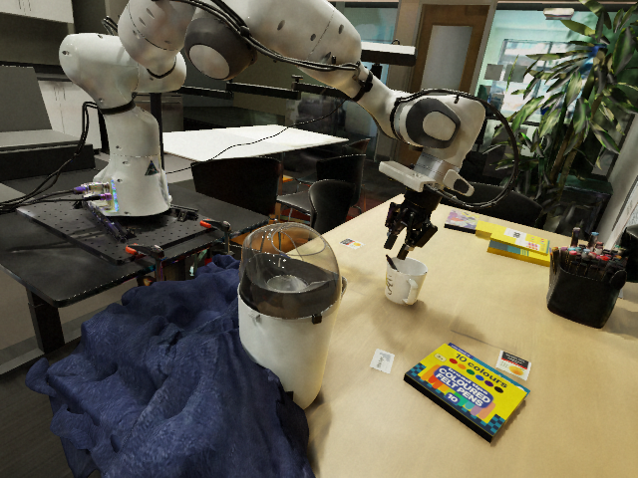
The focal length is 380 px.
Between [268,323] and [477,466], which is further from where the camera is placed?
[477,466]

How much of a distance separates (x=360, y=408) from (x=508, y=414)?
0.24 m

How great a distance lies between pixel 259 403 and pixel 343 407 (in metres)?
0.17

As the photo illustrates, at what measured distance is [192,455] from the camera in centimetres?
46.4

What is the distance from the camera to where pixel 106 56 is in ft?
2.52

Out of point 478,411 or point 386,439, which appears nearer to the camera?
point 386,439

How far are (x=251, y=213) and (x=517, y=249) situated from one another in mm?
862

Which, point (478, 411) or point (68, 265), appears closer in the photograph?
point (478, 411)

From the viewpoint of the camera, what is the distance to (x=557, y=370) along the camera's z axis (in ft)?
2.43

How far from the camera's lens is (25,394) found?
4.720 feet

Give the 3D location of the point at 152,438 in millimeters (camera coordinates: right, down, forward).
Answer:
(-210, 252, 482)

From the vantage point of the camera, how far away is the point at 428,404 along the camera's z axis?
630mm

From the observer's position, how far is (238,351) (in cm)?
55.4

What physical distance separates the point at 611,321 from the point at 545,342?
0.25 meters

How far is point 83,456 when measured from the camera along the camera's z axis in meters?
0.54

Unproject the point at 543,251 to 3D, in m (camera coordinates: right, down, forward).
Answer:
(0.719, 0.040, 1.225)

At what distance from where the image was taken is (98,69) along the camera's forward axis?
2.521 ft
